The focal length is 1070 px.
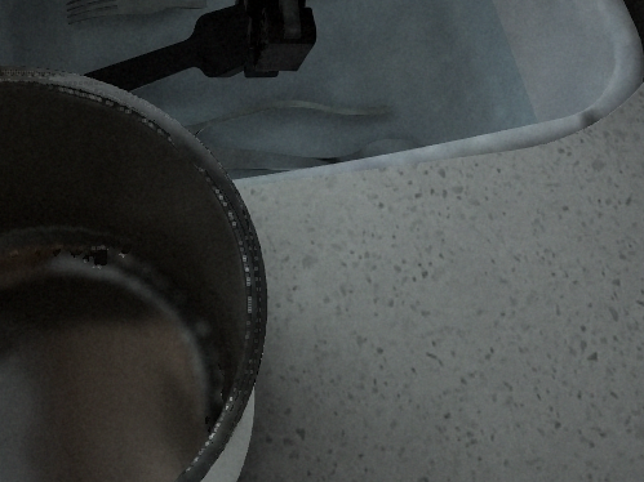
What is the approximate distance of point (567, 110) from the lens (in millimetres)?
608

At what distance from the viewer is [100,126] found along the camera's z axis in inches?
14.16

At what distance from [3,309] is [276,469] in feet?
0.414

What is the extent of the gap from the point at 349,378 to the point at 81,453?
0.106 metres

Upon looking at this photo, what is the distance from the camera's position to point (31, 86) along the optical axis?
34.6cm

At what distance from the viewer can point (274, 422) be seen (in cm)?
41.3

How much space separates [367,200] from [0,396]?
0.554 ft

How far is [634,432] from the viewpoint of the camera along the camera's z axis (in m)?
0.417

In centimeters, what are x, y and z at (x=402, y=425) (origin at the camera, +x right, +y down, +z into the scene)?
(3.1, 7.2, 41.4)

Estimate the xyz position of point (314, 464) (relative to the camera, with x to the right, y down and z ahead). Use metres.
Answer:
(-0.003, 0.085, 0.406)

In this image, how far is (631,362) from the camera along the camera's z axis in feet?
1.410

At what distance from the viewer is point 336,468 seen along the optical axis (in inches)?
15.98

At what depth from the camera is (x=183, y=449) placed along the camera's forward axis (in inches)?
15.88

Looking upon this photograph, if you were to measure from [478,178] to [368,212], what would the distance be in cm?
5.1

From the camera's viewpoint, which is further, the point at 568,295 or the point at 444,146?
the point at 444,146

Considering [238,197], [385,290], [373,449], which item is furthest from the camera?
[385,290]

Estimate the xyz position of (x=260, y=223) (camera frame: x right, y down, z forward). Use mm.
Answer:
(-26, -7, 451)

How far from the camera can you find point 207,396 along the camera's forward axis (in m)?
0.412

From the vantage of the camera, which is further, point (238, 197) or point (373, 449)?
point (373, 449)

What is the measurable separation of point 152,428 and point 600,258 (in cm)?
19.8

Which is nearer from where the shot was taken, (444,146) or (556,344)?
(556,344)

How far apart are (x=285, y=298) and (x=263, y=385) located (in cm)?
3.8

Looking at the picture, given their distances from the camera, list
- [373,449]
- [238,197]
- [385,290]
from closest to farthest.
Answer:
[238,197]
[373,449]
[385,290]
